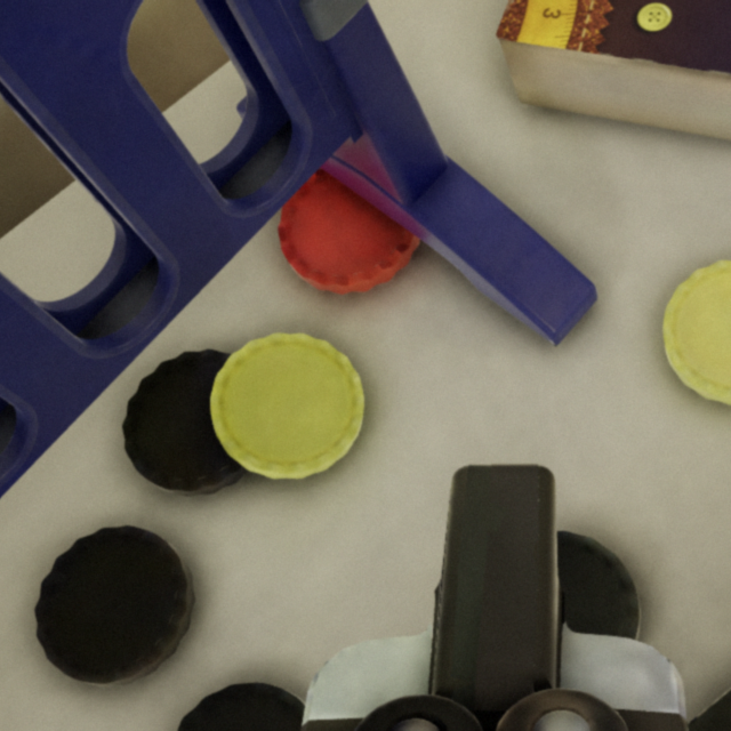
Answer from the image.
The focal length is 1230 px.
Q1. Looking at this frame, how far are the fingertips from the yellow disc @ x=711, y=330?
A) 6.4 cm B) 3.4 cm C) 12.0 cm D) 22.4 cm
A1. C) 12.0 cm

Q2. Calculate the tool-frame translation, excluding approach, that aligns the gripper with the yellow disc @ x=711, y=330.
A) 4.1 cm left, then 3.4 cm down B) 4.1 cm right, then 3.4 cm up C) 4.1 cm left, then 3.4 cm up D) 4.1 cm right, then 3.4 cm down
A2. D) 4.1 cm right, then 3.4 cm down

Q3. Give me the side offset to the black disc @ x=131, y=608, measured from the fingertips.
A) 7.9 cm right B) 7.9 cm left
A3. B) 7.9 cm left

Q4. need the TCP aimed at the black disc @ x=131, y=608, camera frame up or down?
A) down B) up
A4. A) down

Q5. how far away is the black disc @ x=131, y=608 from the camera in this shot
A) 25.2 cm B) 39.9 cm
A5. A) 25.2 cm

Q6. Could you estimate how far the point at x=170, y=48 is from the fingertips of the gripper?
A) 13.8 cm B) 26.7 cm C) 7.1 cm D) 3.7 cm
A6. B) 26.7 cm

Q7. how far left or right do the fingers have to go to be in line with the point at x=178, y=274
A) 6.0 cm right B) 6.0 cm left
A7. B) 6.0 cm left

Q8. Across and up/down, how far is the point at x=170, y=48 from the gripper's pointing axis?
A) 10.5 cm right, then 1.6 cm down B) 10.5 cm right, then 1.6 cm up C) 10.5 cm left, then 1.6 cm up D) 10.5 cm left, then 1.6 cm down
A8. D) 10.5 cm left, then 1.6 cm down

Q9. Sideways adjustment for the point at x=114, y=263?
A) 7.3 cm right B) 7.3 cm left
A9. B) 7.3 cm left

